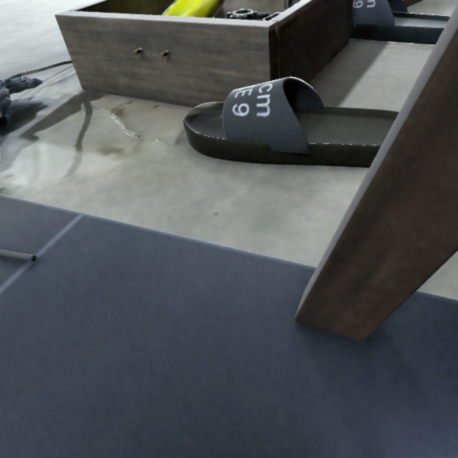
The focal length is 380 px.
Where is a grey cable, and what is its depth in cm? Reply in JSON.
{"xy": [13, 255], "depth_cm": 30.1}
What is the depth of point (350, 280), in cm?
19.0
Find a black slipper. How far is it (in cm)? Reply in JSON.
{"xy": [277, 126], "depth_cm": 37.3}
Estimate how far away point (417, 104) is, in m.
0.120
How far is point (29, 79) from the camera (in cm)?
54.6
